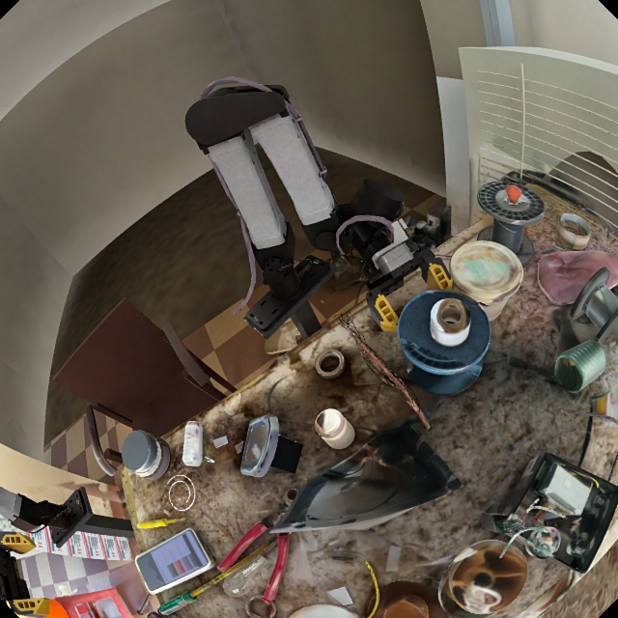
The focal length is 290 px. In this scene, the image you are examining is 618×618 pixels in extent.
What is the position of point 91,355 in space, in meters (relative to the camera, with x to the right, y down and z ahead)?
(-0.741, 0.159, 0.792)

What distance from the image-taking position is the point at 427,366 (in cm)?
33.8

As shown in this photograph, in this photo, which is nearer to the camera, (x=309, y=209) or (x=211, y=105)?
(x=211, y=105)

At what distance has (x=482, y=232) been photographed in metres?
0.535

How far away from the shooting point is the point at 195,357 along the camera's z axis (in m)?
1.099

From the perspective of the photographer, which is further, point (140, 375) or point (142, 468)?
point (140, 375)

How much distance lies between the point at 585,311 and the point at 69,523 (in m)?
1.130

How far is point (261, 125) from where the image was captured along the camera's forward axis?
1.020 ft

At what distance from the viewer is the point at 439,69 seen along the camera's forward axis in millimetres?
803

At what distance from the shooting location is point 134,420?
1.009m

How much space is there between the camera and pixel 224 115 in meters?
0.288

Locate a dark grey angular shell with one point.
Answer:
(354, 482)

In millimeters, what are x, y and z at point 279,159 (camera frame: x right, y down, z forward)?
(-40, -202, 359)

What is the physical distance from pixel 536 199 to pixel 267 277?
1.719ft

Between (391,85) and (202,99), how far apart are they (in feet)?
6.174

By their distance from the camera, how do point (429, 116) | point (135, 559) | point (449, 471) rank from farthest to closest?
point (429, 116), point (135, 559), point (449, 471)

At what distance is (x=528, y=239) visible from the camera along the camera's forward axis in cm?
48.3

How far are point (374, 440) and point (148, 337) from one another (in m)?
0.878
